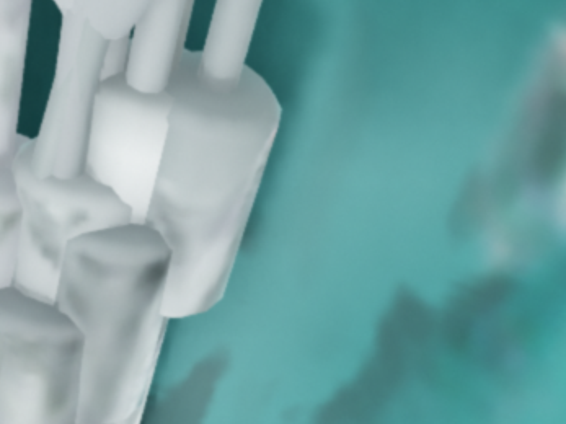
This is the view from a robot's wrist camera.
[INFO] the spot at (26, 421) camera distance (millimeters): 149
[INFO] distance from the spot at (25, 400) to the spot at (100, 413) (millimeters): 10
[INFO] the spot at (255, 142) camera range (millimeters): 135
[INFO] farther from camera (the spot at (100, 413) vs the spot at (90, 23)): spot at (100, 413)
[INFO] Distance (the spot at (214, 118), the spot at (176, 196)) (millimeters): 11
